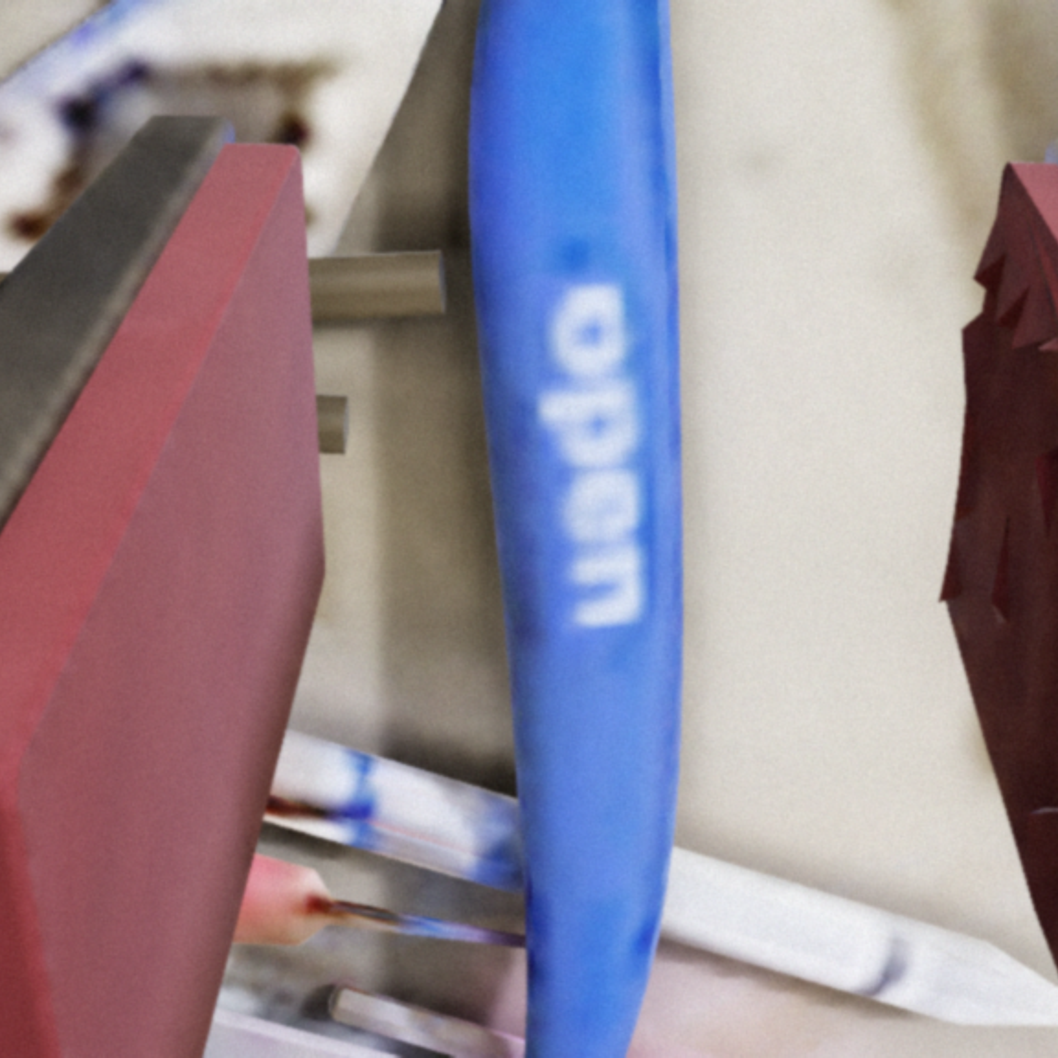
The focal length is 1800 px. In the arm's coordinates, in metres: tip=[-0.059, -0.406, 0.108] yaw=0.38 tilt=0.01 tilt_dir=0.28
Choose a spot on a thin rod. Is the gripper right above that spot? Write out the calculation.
Thin rod: at (482, 1040)
Going straight down, the gripper lands at: (618, 140)
Offset right in the picture ≈ -0.009 m
Offset up in the picture ≈ -0.082 m
Picture right, in the arm's axes = (cos(yaw), sin(yaw)) = (cos(0.38), sin(0.38)) = (0.929, 0.371)
Picture up, in the arm's axes = (-sin(yaw), cos(yaw)) = (-0.371, 0.929)
Move = offset right × picture right + offset up × picture up = -0.009 × (0.929, 0.371) + (-0.082) × (-0.371, 0.929) = (0.022, -0.080) m
Target = tip + move = (-0.059, -0.406) + (0.022, -0.080) = (-0.037, -0.486) m
Distance to move = √(0.022² + (-0.080)²) = 0.083 m
Lined up (within 0.02 m)? 0.083 ≥ 0.02, so no
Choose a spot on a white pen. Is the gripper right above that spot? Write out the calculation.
White pen: at (961, 979)
Going straight down, the gripper lands at: (618, 140)
Offset right in the picture ≈ 0.030 m
Offset up in the picture ≈ -0.070 m
Picture right, in the arm's axes = (cos(yaw), sin(yaw)) = (cos(0.38), sin(0.38)) = (0.929, 0.371)
Picture up, in the arm's axes = (-sin(yaw), cos(yaw)) = (-0.371, 0.929)
Move = offset right × picture right + offset up × picture up = 0.030 × (0.929, 0.371) + (-0.070) × (-0.371, 0.929) = (0.054, -0.054) m
Target = tip + move = (-0.059, -0.406) + (0.054, -0.054) = (-0.005, -0.460) m
Distance to move = √(0.054² + (-0.054)²) = 0.076 m
Lined up (within 0.02 m)? 0.076 ≥ 0.02, so no
